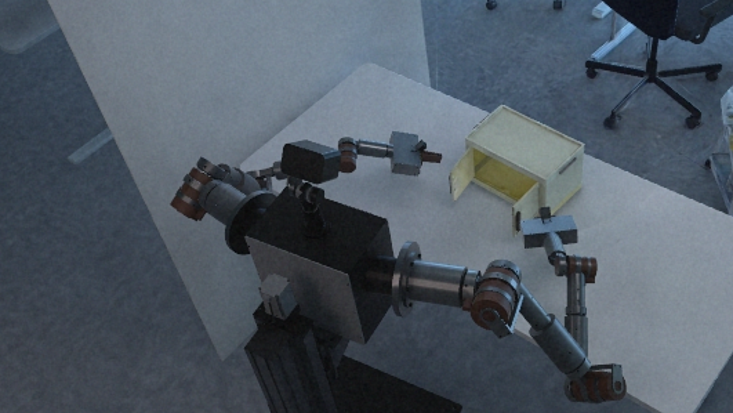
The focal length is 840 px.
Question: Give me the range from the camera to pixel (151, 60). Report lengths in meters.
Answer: 2.5 metres.

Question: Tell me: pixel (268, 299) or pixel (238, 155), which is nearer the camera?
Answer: Pixel (268, 299).

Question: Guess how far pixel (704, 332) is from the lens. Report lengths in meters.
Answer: 2.2 metres.

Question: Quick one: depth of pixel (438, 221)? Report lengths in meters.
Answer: 2.6 metres.

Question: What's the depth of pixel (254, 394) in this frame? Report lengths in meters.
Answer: 3.2 metres.

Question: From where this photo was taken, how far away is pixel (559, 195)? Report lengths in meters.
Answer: 2.5 metres.

